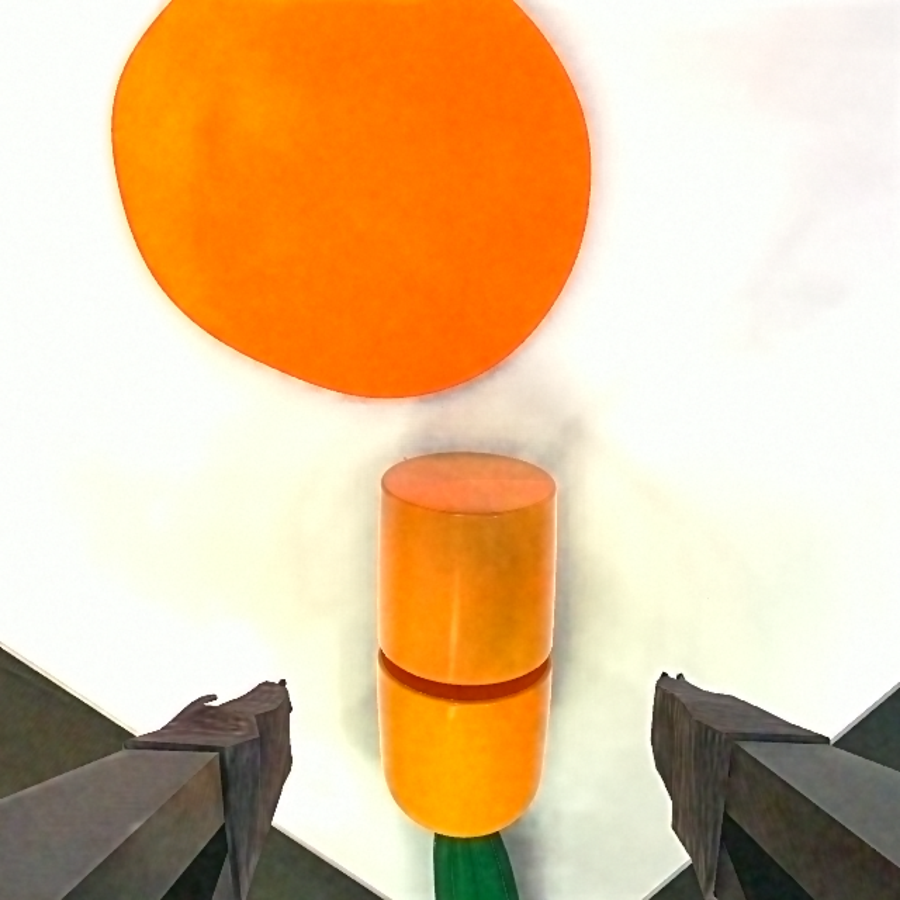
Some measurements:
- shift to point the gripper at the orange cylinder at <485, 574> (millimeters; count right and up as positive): 4, 3
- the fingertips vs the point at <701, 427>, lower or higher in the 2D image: lower
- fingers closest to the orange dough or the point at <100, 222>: orange dough
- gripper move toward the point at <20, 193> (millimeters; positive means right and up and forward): -87, 67, 70
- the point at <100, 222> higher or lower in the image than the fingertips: higher
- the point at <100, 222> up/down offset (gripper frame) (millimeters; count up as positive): 62
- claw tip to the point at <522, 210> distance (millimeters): 92
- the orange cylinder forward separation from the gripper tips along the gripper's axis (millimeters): 34
